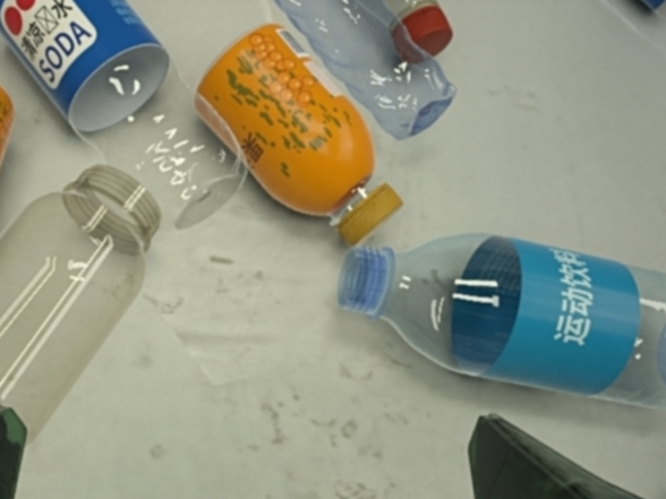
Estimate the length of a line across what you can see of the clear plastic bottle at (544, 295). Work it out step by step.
Real size ≈ 7.2 cm
Endpoints: (528, 385), (554, 246)
Size in the image = √((554 − 528)² + (385 − 246)²) = 141 px
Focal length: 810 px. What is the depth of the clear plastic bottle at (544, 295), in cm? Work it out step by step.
Depth = focal length × real size / size in the image = 810 × 7.2 / 141 = 41.4 cm
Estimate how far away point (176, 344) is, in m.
0.412
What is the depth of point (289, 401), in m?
0.417
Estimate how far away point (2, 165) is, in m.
0.423
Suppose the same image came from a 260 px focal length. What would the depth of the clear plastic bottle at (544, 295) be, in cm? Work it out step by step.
Depth = focal length × real size / size in the image = 260 × 7.2 / 141 = 13.3 cm
